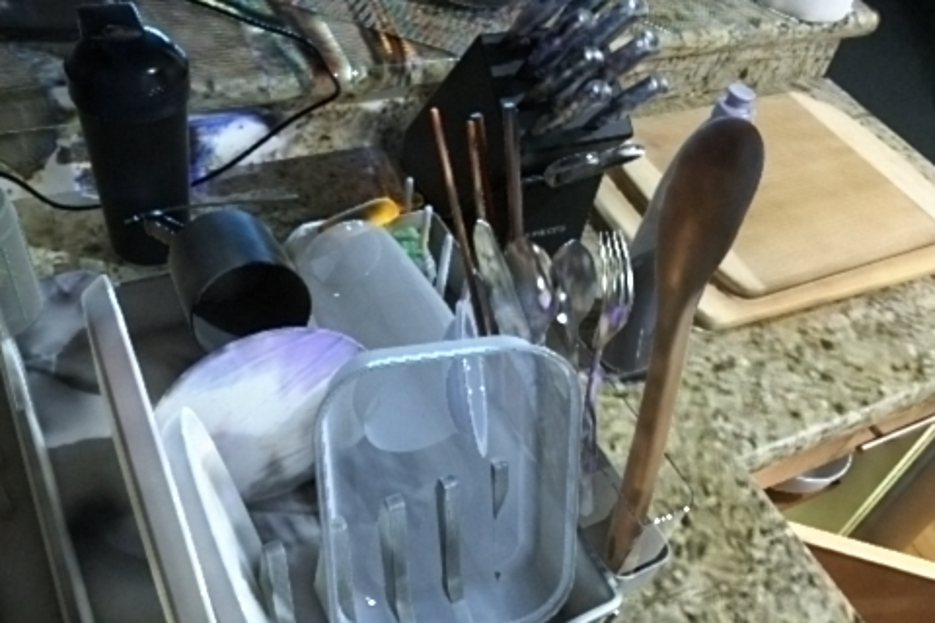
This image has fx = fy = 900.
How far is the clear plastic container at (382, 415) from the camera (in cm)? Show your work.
True size ≈ 15.8 cm
Edge pixels: (319, 510), (578, 486)
Apparent size = √((578 - 319)² + (510 - 486)²) = 260 px
Depth = focal length · true size / apparent size = 900 · 15.8 / 260 = 54.7 cm
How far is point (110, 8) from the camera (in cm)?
67.0
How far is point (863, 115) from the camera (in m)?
1.239
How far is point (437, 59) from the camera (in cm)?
92.4
